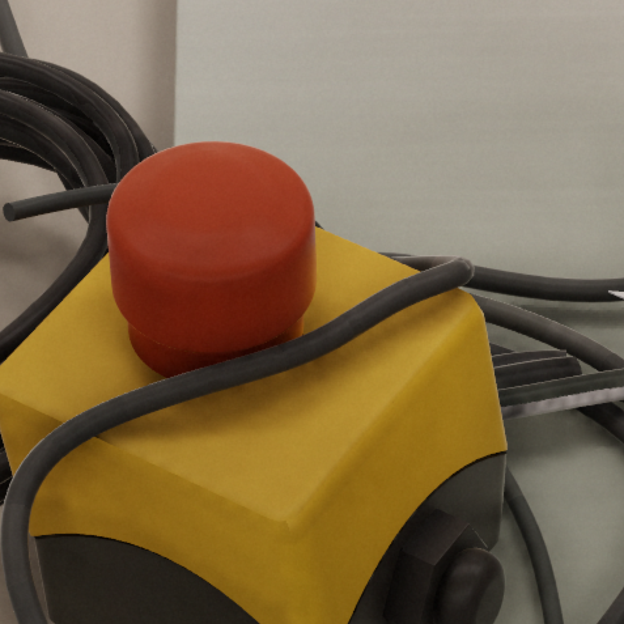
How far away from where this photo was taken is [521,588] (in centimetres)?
65.9

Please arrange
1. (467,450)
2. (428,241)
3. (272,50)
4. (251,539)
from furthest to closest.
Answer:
(272,50)
(428,241)
(467,450)
(251,539)

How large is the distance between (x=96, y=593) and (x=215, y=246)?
7.9 cm

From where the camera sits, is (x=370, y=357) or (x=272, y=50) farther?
(x=272, y=50)

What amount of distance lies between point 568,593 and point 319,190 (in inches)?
5.21

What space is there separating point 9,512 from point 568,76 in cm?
23.6

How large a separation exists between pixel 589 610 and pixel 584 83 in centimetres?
16.7

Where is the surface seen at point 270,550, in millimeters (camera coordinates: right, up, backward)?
(-7, -42, -595)

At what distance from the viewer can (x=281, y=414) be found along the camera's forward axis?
610mm

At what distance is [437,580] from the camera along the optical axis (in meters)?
0.62

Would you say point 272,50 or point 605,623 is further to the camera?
point 272,50

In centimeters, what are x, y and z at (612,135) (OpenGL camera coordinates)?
(6.8, 4.0, -76.5)

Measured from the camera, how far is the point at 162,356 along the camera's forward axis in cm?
61.5

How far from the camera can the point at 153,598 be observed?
2.055 ft

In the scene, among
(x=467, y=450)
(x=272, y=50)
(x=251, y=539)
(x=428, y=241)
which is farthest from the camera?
(x=272, y=50)

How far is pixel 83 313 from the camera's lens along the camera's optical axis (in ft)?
2.07

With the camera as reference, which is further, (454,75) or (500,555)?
(454,75)

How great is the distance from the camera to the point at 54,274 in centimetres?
75.1

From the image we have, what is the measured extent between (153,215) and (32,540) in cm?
11.0

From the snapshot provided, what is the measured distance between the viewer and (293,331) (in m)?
0.62

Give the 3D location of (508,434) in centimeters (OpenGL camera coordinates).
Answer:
(4.0, -2.5, -69.2)

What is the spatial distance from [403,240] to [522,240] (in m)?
0.03

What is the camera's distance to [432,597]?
0.62 m
